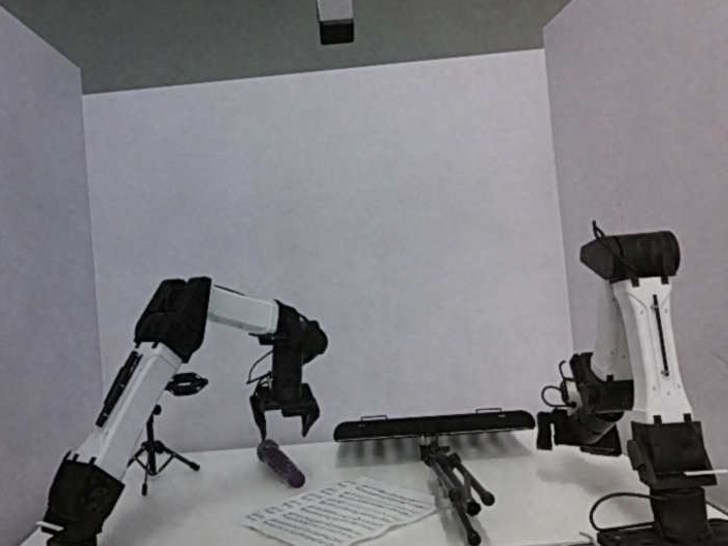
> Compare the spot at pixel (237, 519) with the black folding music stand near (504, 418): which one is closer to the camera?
The spot at pixel (237, 519).
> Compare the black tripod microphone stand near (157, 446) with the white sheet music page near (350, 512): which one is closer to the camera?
The white sheet music page.
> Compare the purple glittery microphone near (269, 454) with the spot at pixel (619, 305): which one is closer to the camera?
The spot at pixel (619, 305).
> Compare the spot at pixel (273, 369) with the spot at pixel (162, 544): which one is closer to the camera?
The spot at pixel (162, 544).
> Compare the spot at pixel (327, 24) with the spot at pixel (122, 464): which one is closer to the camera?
The spot at pixel (327, 24).
